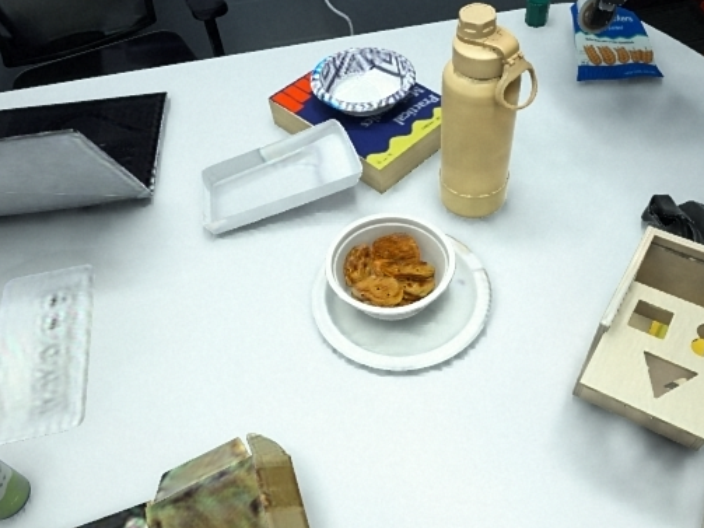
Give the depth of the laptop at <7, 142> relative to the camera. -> around 72.6 centimeters
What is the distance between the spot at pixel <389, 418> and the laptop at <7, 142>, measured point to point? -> around 51.7 centimeters
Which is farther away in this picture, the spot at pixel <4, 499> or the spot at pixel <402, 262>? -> the spot at pixel <402, 262>
